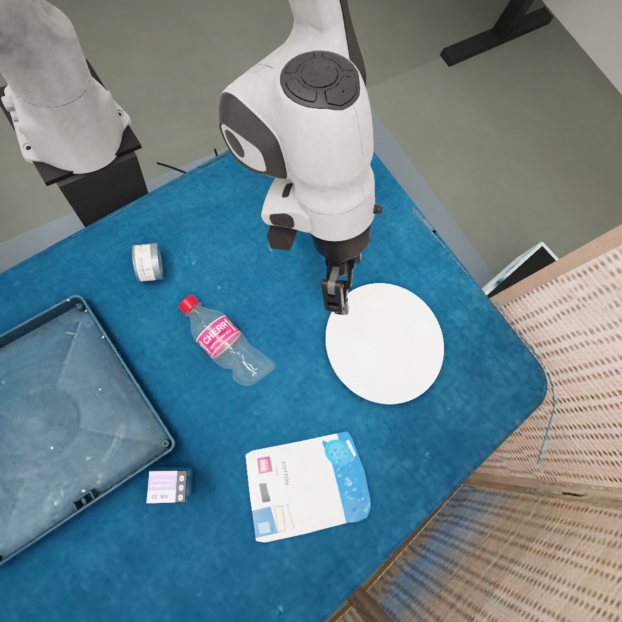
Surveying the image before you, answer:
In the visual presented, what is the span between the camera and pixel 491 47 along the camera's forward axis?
1998mm

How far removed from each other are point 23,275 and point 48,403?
0.208 meters

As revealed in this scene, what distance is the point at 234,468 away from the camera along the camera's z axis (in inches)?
26.64

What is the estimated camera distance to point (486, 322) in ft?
2.700

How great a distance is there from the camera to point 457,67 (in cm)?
194.7

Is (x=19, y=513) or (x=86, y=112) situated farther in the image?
(x=86, y=112)

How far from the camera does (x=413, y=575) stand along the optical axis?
42.66 inches

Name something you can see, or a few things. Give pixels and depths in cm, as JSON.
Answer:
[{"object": "clear plastic bottle", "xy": [248, 366], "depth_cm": 66.3}, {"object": "white plate", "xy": [368, 356], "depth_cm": 75.7}]

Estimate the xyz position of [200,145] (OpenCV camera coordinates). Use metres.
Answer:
(-0.398, -0.598, 1.617)

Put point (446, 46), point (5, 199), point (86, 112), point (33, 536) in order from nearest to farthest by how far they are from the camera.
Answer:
point (33, 536) < point (86, 112) < point (5, 199) < point (446, 46)

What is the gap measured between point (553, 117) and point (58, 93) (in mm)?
2026

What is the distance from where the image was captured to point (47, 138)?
2.287 feet

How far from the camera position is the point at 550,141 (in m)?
1.919

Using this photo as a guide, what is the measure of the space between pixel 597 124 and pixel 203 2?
177.0cm

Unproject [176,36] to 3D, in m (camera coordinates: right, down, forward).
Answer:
(-0.521, -1.064, 1.734)

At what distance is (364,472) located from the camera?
2.315 ft

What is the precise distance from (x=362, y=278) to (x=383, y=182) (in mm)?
208

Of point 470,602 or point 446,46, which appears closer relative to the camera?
point 470,602
